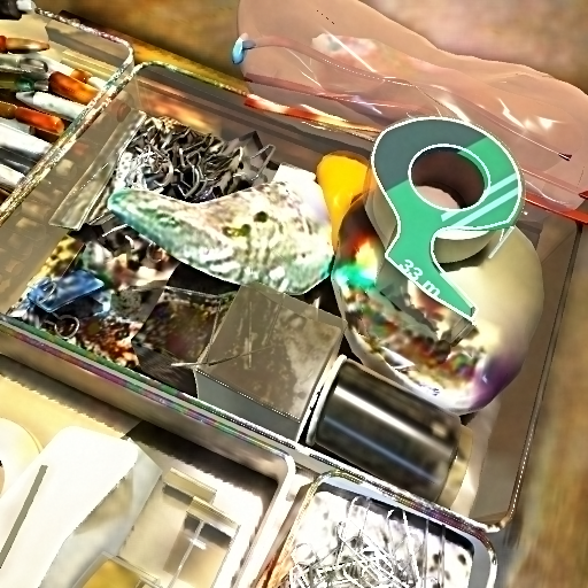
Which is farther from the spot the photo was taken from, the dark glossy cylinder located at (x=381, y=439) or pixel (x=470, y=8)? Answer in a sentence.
As for the dark glossy cylinder located at (x=381, y=439) and pixel (x=470, y=8), the farther away is pixel (x=470, y=8).
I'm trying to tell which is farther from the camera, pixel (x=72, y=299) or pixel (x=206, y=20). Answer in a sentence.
Between pixel (x=72, y=299) and pixel (x=206, y=20), the object deeper in the scene is pixel (x=206, y=20).
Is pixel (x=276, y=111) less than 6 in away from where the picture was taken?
nope
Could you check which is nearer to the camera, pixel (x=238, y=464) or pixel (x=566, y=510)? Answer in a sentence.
The nearer to the camera, of pixel (x=238, y=464) and pixel (x=566, y=510), is pixel (x=566, y=510).
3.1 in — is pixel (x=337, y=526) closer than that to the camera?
nope
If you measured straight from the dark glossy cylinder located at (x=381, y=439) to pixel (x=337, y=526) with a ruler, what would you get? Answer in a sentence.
A straight line from the dark glossy cylinder located at (x=381, y=439) to pixel (x=337, y=526) would be 1.4 in long.
